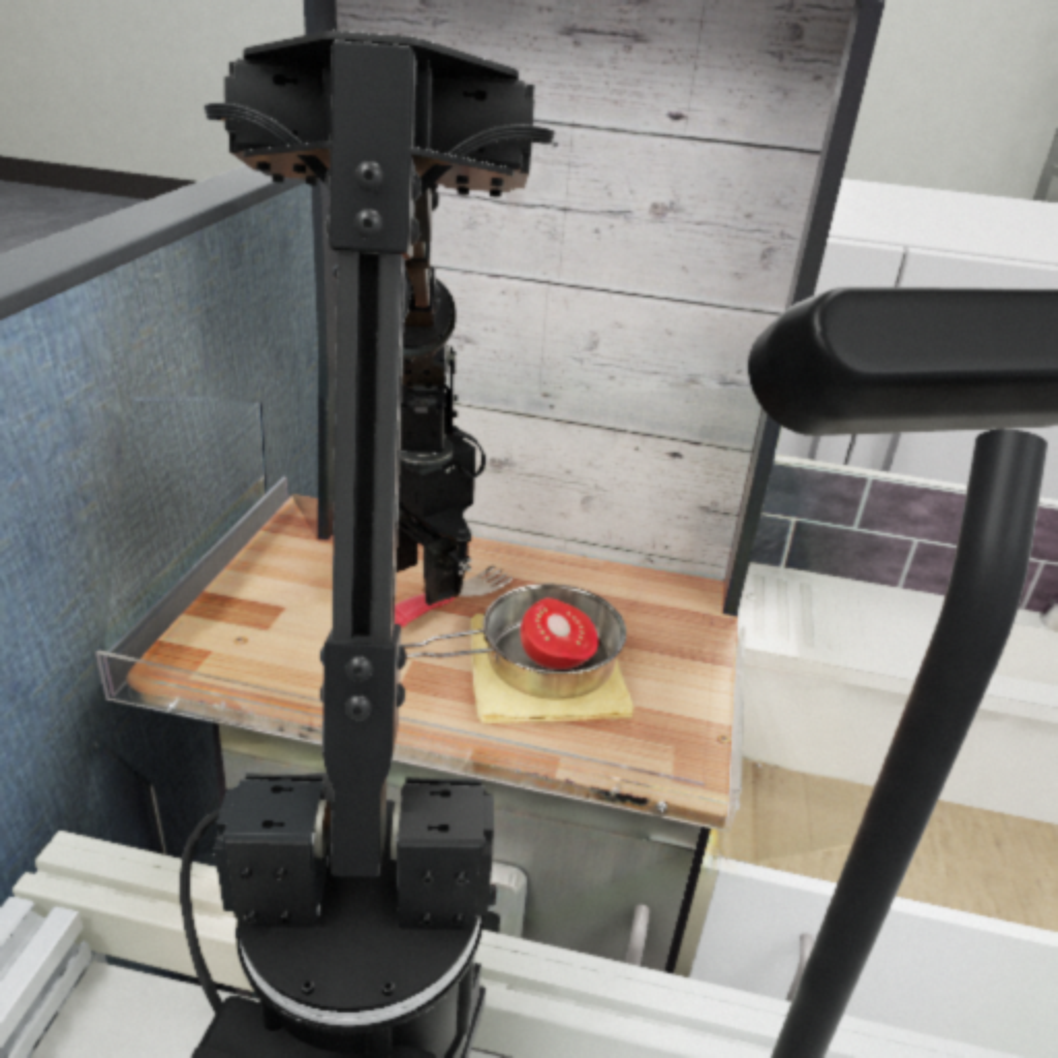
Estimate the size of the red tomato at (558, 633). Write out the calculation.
True size ≈ 4.9 cm
Edges: (558, 601), (558, 668)
Apparent size = 668 − 601 = 67 px
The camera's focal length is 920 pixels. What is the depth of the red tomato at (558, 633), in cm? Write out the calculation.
Depth = focal length × true size / apparent size = 920 × 4.9 / 67 = 67.3 cm
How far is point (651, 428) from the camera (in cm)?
70.8
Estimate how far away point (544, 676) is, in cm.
60.4
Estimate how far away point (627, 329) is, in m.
0.673
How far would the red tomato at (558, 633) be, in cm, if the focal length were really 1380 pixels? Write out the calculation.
Depth = focal length × true size / apparent size = 1380 × 4.9 / 67 = 100.9 cm
